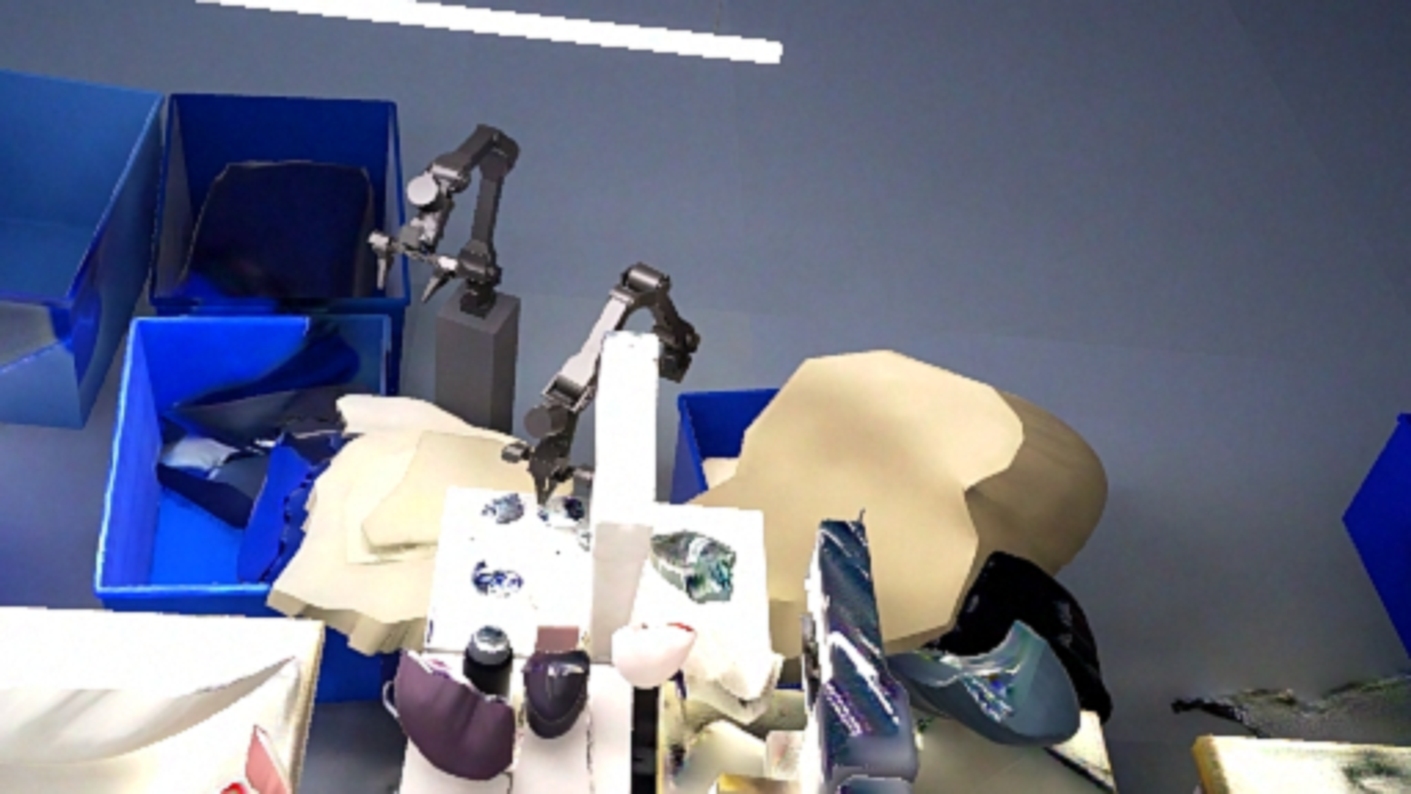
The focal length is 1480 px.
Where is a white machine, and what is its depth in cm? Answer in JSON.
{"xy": [615, 558], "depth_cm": 243.4}
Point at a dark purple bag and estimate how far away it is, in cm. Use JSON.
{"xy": [458, 718], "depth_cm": 234.4}
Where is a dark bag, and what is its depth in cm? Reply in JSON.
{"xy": [555, 718], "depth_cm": 235.8}
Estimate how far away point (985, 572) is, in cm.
320.9
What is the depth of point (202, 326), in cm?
356.2
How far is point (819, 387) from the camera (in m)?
3.32
